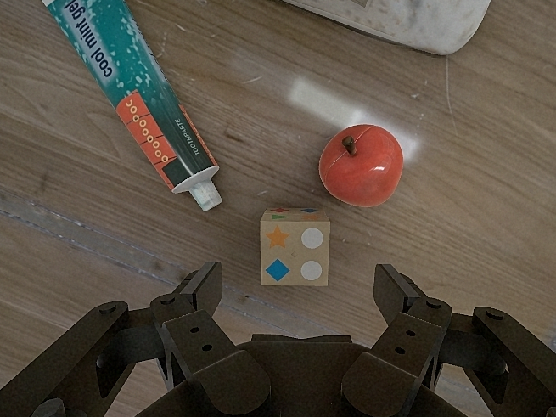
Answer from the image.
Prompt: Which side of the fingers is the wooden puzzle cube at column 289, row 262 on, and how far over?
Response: 0.5cm to the left

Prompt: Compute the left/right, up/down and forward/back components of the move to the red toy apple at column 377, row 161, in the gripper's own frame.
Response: 4.9cm to the right, 6.2cm up and 2.8cm forward

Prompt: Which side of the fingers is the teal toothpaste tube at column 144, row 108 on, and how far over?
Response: 10.2cm to the left

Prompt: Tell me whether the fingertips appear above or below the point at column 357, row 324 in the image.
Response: above

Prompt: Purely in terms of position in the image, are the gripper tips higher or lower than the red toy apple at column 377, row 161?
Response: lower

